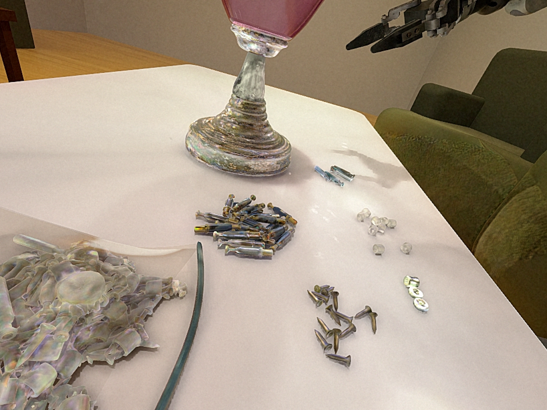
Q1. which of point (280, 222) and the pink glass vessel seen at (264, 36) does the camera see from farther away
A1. pink glass vessel seen at (264, 36)

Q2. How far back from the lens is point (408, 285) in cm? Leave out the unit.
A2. 22.5

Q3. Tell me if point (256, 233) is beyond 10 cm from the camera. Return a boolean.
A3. true

